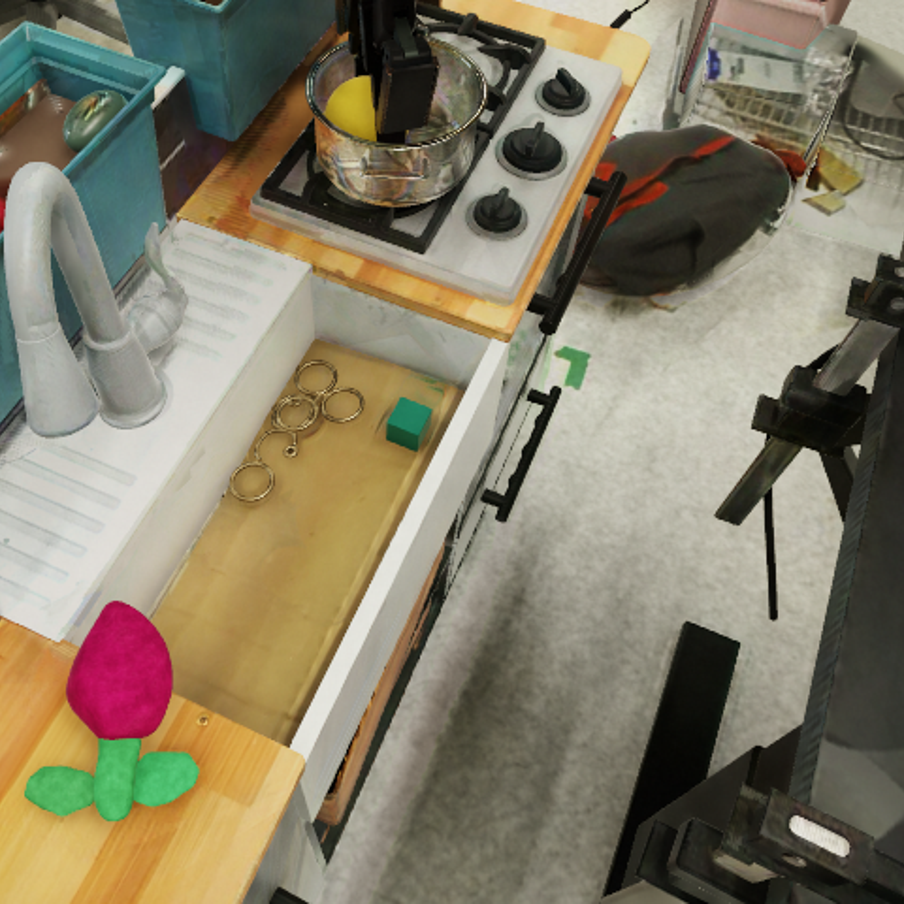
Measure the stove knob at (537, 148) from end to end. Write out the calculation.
Actual size ≈ 4.5 cm
Edge pixels: (506, 160), (557, 141)
Size in pixels = √((557 − 506)² + (160 − 141)²) = 54 px
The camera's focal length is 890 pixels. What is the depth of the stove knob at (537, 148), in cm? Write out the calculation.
Distance from the camera = focal length × actual size / size in pixels = 890 × 4.5 / 54 = 74.2 cm
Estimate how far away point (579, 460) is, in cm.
126.2
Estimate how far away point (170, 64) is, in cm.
62.8
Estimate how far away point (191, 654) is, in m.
0.61
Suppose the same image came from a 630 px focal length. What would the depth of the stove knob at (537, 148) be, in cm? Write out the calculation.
Distance from the camera = focal length × actual size / size in pixels = 630 × 4.5 / 54 = 52.5 cm
